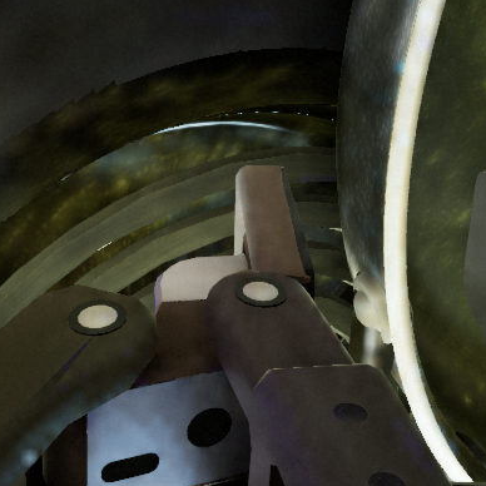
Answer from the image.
**Tell me if the tool tip is pointed at the spot at pixel (416, 97) with no more than 3 cm of miss. Return a boolean.**
True

**Estimate the straight-line distance from the gripper tips to the spot at pixel (439, 278).**
From the fingertips, the distance to the spot at pixel (439, 278) comes to 11.8 cm.

**By how much should the gripper move forward to bring its tips level with the spot at pixel (416, 97)?**
The along-axis distance from the fingertips to the spot at pixel (416, 97) works out to 3.0 cm.

